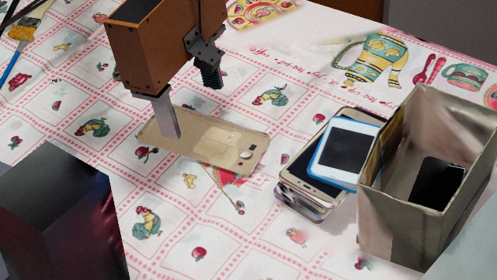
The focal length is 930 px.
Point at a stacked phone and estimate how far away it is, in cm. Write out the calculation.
Pixel: (294, 201)
Edges: (276, 188), (327, 216)
Apparent size = sqrt((327 - 276)^2 + (216 - 188)^2) = 58 px
Real size: about 6.9 cm
Distance from the camera = focal length * real size / apparent size = 930 * 6.9 / 58 = 110.6 cm
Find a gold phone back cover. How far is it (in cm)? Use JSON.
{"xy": [207, 134], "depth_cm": 114.7}
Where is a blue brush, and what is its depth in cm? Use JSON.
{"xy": [17, 53], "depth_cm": 127.3}
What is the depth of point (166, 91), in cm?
101.0
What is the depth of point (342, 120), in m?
1.083
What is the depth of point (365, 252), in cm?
100.2
